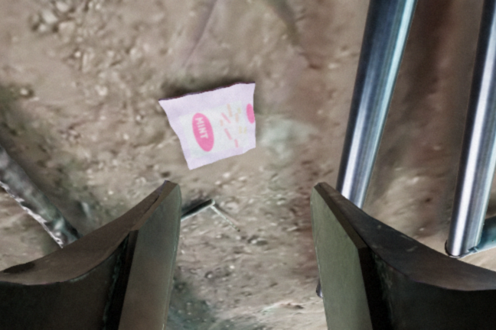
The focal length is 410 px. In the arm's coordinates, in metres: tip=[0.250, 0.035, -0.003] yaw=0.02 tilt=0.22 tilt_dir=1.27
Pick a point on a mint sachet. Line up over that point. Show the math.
Mint sachet: at (216, 112)
Where the gripper would land: (230, 61)
Gap right in the picture ≈ -0.009 m
Gap up in the picture ≈ -0.028 m
Picture right, in the arm's axes = (cos(yaw), sin(yaw)) = (cos(0.02), sin(0.02)) = (1.000, 0.020)
Picture up, in the arm's axes = (-sin(yaw), cos(yaw)) = (-0.020, 1.000)
Move = gap right × picture right + gap up × picture up = -0.009 × (1.000, 0.020) + (-0.028) × (-0.020, 1.000) = (-0.008, -0.028) m
Goal = tip + move = (0.250, 0.035) + (-0.008, -0.028) = (0.242, 0.007) m
Length of the move = √((-0.008)² + (-0.028)²) = 0.029 m
Lined up before the move (within 0.02 m)? 0.029 ≥ 0.02, so no
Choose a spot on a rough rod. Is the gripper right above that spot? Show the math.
Rough rod: at (37, 202)
Where the gripper would land: (230, 61)
Gap right in the picture ≈ -0.127 m
Gap up in the picture ≈ -0.088 m
Picture right, in the arm's axes = (cos(yaw), sin(yaw)) = (cos(0.02), sin(0.02)) = (1.000, 0.020)
Picture up, in the arm's axes = (-sin(yaw), cos(yaw)) = (-0.020, 1.000)
Move = gap right × picture right + gap up × picture up = -0.127 × (1.000, 0.020) + (-0.088) × (-0.020, 1.000) = (-0.125, -0.091) m
Goal = tip + move = (0.250, 0.035) + (-0.125, -0.091) = (0.125, -0.056) m
Length of the move = √((-0.125)² + (-0.091)²) = 0.155 m
Lined up (within 0.02 m)? 0.155 ≥ 0.02, so no
